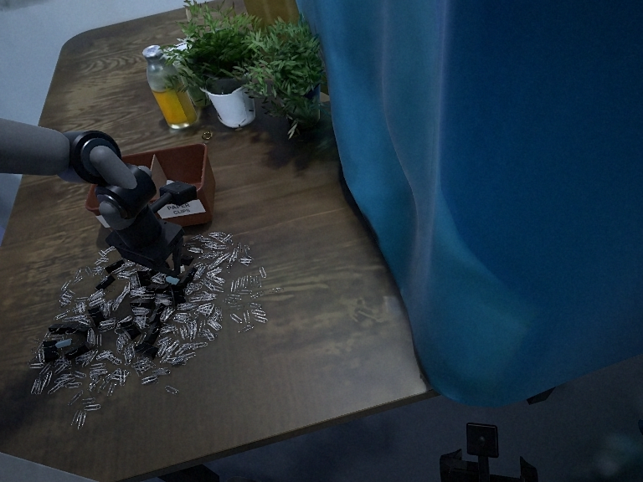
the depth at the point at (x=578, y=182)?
approximately 25.8 centimeters
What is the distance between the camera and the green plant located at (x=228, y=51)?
approximately 84.8 centimeters
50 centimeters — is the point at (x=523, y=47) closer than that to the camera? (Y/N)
Y
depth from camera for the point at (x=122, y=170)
approximately 53.6 centimeters
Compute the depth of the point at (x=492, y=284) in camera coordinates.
approximately 35.2 centimeters
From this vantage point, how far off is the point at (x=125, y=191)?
approximately 54.2 centimeters
